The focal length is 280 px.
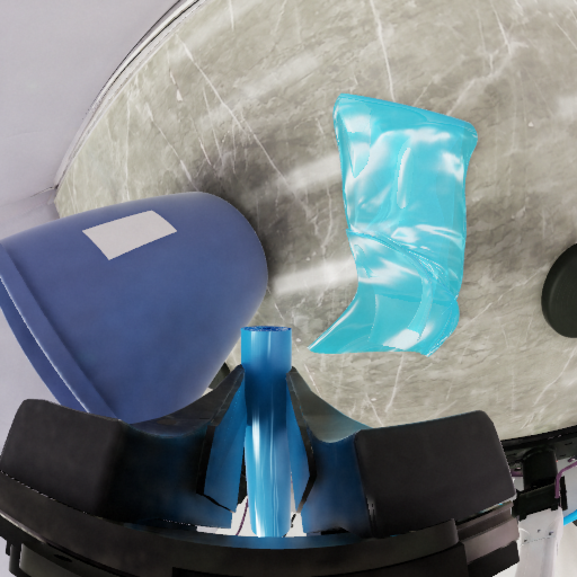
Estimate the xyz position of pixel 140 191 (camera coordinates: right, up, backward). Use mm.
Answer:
(-227, 149, -376)

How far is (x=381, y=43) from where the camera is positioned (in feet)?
0.58

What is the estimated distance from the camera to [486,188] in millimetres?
202

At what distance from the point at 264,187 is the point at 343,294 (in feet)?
0.49

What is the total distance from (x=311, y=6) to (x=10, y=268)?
0.33 metres

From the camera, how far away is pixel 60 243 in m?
0.14

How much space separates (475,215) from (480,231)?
0.02m

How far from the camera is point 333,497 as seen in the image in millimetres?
38

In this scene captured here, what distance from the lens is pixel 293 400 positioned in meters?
0.09

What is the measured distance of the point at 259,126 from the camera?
26.3 centimetres

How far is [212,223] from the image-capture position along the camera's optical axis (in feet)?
0.86

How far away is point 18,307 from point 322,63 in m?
0.30

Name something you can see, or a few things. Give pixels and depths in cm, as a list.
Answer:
- blue trash bag (424, 200): 22.7 cm

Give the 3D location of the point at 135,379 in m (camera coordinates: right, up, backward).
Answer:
(-0.092, -0.055, -0.148)

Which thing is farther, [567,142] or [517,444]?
[517,444]

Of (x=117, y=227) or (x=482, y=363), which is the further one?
(x=482, y=363)

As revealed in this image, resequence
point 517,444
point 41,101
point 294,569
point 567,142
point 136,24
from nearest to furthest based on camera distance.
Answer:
point 294,569, point 567,142, point 136,24, point 41,101, point 517,444

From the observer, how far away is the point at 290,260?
0.33 meters
